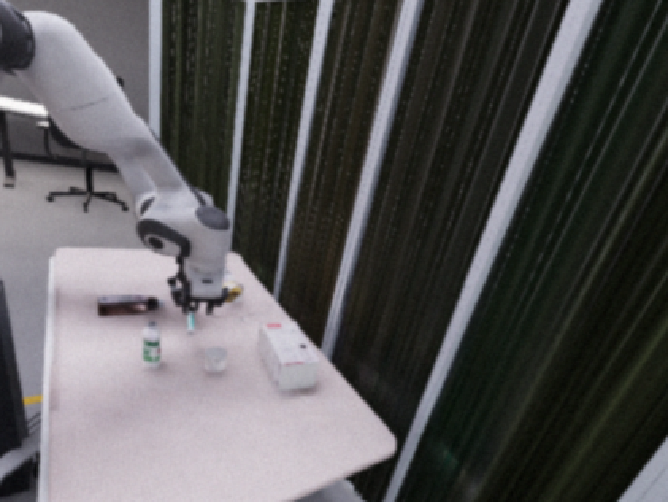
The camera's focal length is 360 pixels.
- Would you say the point at 221,499 sits under 100cm away from the camera?
- yes
- Is the dark brown bottle at 127,307 set back farther from the camera than the point at 218,350?
- yes
- Along the viewing direction, how far away is the white product box at 292,362? (Unit: cm) Roughly is fine. Tell me briefly.
- 88cm, roughly.
- Tell me the distance between the dark brown bottle at 127,307 and the white product box at 292,362. (Unit: cm) Roughly is fine. Tell me briefly.
- 53cm
- The point at 181,269 — depth? (Unit: cm) Roughly is fine. Tell me briefly.
- Its depth is about 108cm.
- What is the distance between the camera and the point at 175,494? (Unit: cm) Roughly is fine. Tell me briefly.
- Depth: 60cm.
- Along the viewing direction, how far away is the point at 207,472? (Unit: cm) Roughly is fine. Tell me briefly.
- It's roughly 65cm from the lens.
- Give the depth of the point at 67,42 relative to the camera. (Unit: cm) Roughly is fine. Tell me briefly.
- It's about 63cm away.
